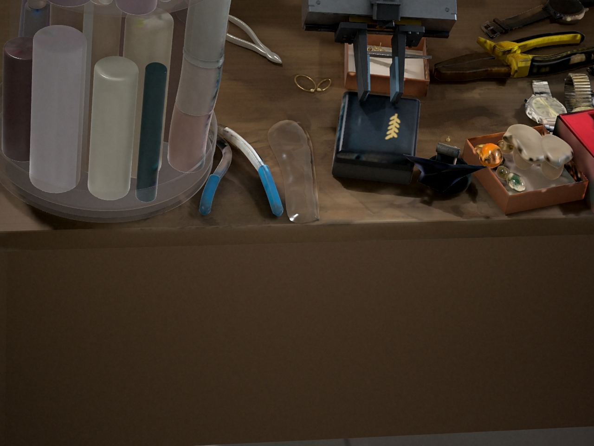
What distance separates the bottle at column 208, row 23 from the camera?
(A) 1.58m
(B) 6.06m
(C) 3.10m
A
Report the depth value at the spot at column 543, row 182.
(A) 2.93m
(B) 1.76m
B
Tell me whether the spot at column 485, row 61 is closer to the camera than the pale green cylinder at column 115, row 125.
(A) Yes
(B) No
B
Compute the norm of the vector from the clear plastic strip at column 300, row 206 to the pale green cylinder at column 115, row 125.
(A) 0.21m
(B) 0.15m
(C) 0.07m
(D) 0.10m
A
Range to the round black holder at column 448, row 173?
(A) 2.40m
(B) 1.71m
B
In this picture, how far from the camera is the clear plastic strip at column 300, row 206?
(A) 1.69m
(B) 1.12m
A
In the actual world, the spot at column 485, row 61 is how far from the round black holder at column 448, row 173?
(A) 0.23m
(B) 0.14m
A
